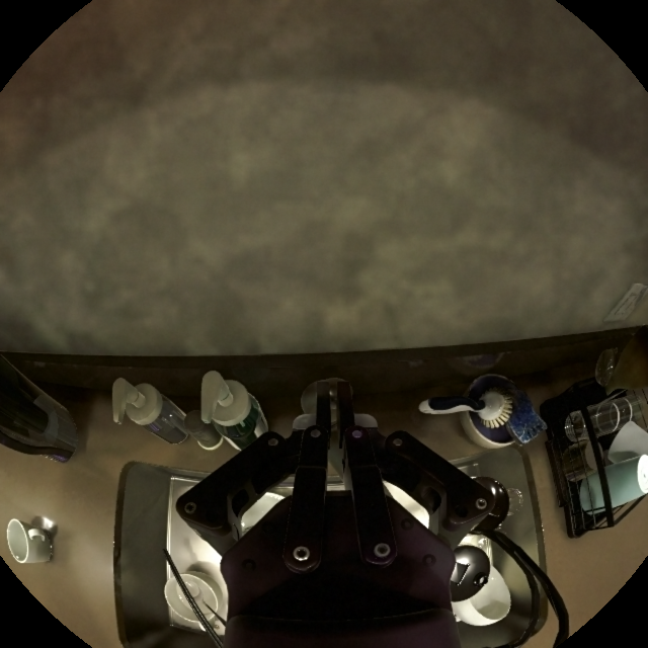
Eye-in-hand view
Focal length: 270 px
what is distance of the dish brush near (485, 409) to the camera
Give it in cm. Format: JSON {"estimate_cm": 36.7}
How much more distant from the viewpoint is the black dish rack near (561, 406) than the glass bottle near (619, 411) in cm? Format: JSON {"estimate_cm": 12.8}
pixel (560, 172) vs the blue scrubber sponge near (520, 429), which is further away
Format: JSON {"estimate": "blue scrubber sponge near (520, 429)"}
Is the separation between pixel (271, 300) and the camera under 70 cm? Format: JSON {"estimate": true}
Which is further into the scene, pixel (200, 564) or pixel (338, 517)? Format: JSON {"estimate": "pixel (200, 564)"}
Tell me the distance from the viewpoint to pixel (432, 184). Give it in cm. Format: JSON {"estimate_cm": 19.2}
If you stretched a string from pixel (271, 300) straight to the dish brush near (485, 409), how long would it be in cm? Format: JSON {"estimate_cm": 35.8}
Check whether the distance from the camera to pixel (495, 257) is below 43 cm. Format: JSON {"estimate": true}
